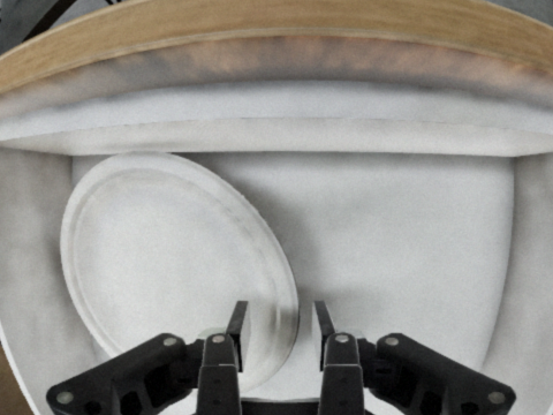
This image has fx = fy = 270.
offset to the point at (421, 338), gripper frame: Right by 10.7 cm, down by 4.9 cm, forward by 3.1 cm.
